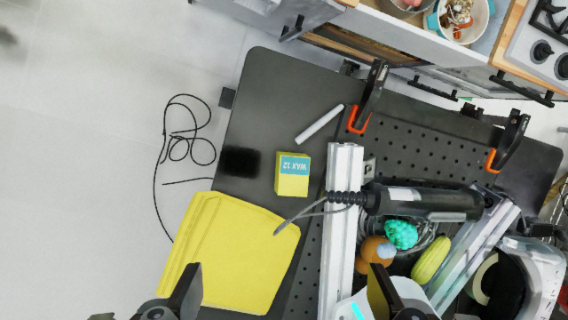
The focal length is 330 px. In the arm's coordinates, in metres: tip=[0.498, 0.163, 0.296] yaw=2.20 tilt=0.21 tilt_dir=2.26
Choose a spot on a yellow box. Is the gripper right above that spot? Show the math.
Yellow box: pixel (290, 169)
Spot straight below the gripper: (240, 156)
Gap right in the picture ~ 0.069 m
Gap up in the picture ~ -0.016 m
Picture right, in the arm's axes = (cos(yaw), sin(yaw)) = (cos(2.20), sin(2.20)) = (-0.589, 0.808)
Picture up, in the arm's axes = (-sin(yaw), cos(yaw)) = (-0.808, -0.589)
Move = gap right * picture right + gap up * picture up = 0.069 * (-0.589, 0.808) + (-0.016) * (-0.808, -0.589) = (-0.028, 0.065) m
Target = tip + move = (0.498, 0.163) + (-0.028, 0.065) = (0.470, 0.228) m
Distance to move = sqrt((-0.028)**2 + 0.065**2) = 0.071 m
Lined up (within 0.02 m)? 0.071 >= 0.02, so no
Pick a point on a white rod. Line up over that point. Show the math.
White rod: pixel (325, 118)
Spot straight below the gripper: (240, 156)
Gap right in the picture ~ 0.125 m
Gap up in the picture ~ 0.053 m
Picture right, in the arm's axes = (cos(yaw), sin(yaw)) = (cos(2.20), sin(2.20)) = (-0.589, 0.808)
Picture up, in the arm's axes = (-sin(yaw), cos(yaw)) = (-0.808, -0.589)
Move = gap right * picture right + gap up * picture up = 0.125 * (-0.589, 0.808) + 0.053 * (-0.808, -0.589) = (-0.116, 0.070) m
Target = tip + move = (0.498, 0.163) + (-0.116, 0.070) = (0.382, 0.233) m
Distance to move = sqrt((-0.116)**2 + 0.070**2) = 0.135 m
Lined up before moving (within 0.02 m)? 0.135 >= 0.02, so no
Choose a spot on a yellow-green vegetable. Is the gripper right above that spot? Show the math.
Yellow-green vegetable: pixel (426, 270)
Spot straight below the gripper: (240, 156)
Gap right in the picture ~ 0.296 m
Gap up in the picture ~ -0.197 m
Picture right, in the arm's axes = (cos(yaw), sin(yaw)) = (cos(2.20), sin(2.20)) = (-0.589, 0.808)
Picture up, in the arm's axes = (-sin(yaw), cos(yaw)) = (-0.808, -0.589)
Move = gap right * picture right + gap up * picture up = 0.296 * (-0.589, 0.808) + (-0.197) * (-0.808, -0.589) = (-0.015, 0.355) m
Target = tip + move = (0.498, 0.163) + (-0.015, 0.355) = (0.483, 0.518) m
Distance to move = sqrt((-0.015)**2 + 0.355**2) = 0.355 m
Lined up (within 0.02 m)? 0.355 >= 0.02, so no
